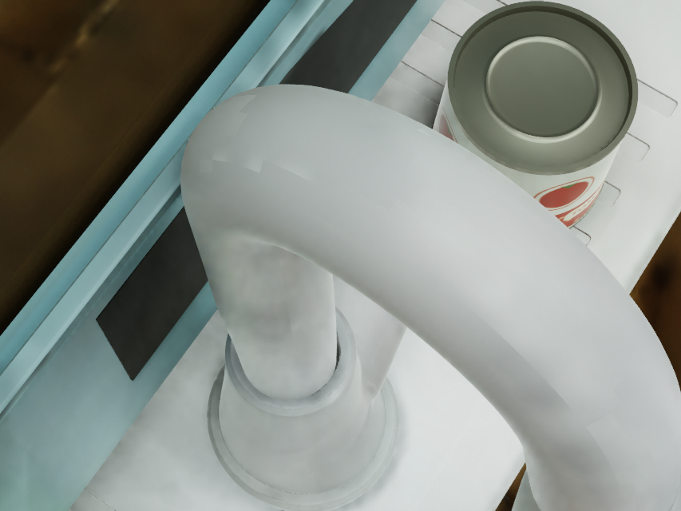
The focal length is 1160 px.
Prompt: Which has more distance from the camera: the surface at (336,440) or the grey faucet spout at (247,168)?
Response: surface at (336,440)

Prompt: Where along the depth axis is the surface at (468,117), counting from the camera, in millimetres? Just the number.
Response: 299

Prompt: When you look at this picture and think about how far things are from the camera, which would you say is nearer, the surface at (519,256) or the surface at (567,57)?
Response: surface at (519,256)

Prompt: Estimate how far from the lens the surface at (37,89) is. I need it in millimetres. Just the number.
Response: 185

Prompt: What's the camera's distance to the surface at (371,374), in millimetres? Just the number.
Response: 281

